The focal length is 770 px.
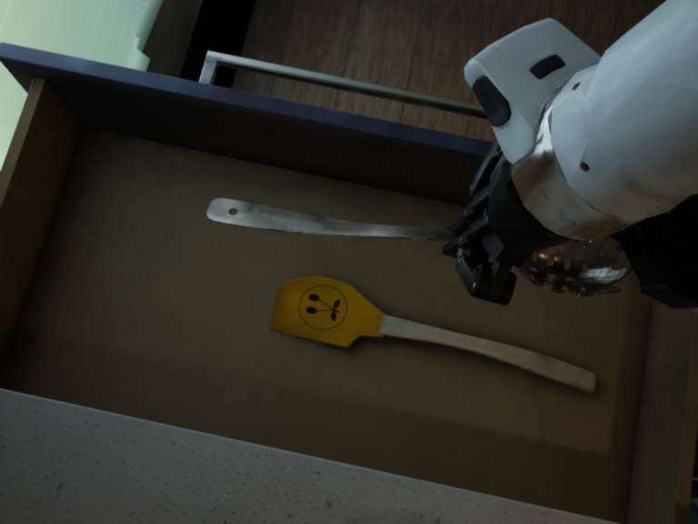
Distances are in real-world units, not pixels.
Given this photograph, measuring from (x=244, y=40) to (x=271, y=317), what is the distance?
1031 millimetres

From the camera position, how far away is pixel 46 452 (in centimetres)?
55.2

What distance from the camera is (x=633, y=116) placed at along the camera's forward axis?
34.2 cm

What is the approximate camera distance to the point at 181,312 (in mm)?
759

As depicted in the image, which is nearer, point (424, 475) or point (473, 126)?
point (424, 475)

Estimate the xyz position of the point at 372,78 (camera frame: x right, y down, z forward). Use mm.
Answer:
(49, -384, 1620)

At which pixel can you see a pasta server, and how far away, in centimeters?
(248,215), 66.1 centimeters

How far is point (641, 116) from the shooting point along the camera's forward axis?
1.111 ft

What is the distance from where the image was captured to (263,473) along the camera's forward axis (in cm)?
54.9

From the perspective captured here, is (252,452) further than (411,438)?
No

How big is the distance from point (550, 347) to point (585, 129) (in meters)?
0.41

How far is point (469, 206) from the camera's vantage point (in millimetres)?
587

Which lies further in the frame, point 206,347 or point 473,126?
point 473,126

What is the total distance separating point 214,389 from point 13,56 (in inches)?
13.84

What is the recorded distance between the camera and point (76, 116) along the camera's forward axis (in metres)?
0.78

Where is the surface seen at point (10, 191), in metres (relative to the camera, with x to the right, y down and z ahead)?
(-0.301, -0.063, 0.688)

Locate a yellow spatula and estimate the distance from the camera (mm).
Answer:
(313,318), 753 mm

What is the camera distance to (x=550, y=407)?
73.9 cm

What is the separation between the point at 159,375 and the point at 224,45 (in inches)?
40.17
